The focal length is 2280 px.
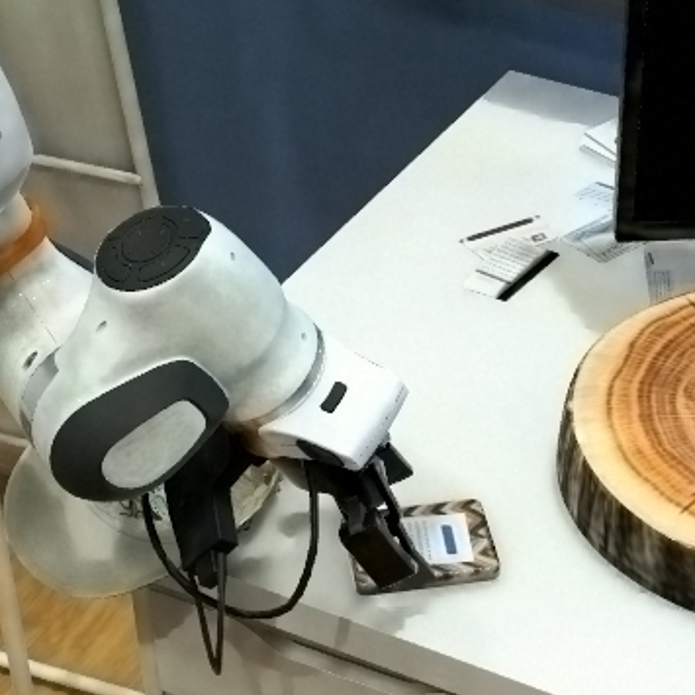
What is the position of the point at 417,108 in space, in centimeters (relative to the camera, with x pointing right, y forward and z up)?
(7.0, 229.2, 23.7)

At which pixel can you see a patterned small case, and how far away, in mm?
(470, 574), 1583 mm

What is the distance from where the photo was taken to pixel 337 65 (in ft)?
7.601

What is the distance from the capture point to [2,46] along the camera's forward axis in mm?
2305

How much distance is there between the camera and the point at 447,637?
1545mm

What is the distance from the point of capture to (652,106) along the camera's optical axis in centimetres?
169.2

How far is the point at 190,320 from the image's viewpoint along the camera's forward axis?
4.382ft

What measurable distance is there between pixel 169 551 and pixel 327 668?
14.3cm

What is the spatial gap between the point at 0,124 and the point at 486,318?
722 mm

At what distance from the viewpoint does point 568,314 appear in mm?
1858

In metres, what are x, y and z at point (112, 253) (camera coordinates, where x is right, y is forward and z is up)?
(-0.137, 1.344, 0.054)

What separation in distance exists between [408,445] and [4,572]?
1.892 feet

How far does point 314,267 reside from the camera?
6.322 feet

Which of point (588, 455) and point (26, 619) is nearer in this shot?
point (588, 455)

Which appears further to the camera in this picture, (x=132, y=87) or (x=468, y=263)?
(x=132, y=87)

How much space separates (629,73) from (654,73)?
0.064ft

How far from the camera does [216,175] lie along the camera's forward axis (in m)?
2.482
